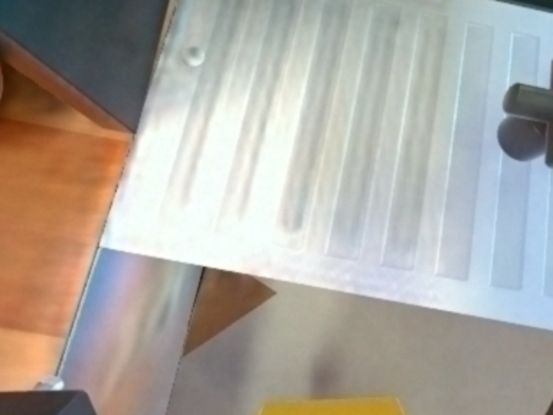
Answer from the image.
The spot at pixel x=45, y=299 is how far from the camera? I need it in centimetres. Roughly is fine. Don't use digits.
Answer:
Eleven centimetres.
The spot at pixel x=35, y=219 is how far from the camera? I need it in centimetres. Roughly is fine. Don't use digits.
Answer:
Twelve centimetres.
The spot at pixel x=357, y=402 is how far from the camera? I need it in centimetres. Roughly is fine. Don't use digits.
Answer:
Fourteen centimetres.
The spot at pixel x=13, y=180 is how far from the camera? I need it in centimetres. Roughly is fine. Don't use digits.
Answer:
Twelve centimetres.
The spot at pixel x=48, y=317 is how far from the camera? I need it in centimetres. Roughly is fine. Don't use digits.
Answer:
Eleven centimetres.
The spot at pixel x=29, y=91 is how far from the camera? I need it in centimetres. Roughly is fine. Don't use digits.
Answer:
Thirteen centimetres.
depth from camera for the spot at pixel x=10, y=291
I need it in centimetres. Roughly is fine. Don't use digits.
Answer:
Twelve centimetres.
